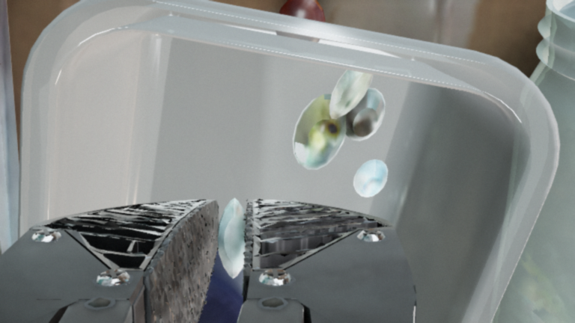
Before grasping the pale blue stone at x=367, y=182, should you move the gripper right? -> yes
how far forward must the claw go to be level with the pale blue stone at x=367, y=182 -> 35 millimeters
